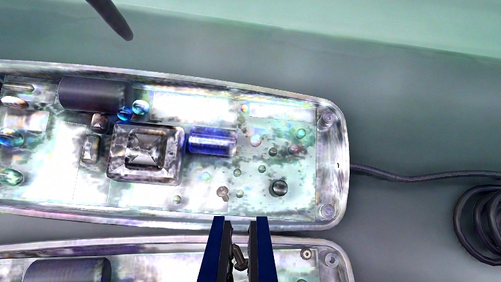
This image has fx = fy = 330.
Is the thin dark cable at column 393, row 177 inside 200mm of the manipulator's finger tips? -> yes
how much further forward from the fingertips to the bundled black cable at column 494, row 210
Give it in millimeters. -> 39mm
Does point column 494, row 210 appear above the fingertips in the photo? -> yes
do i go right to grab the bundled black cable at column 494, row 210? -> yes
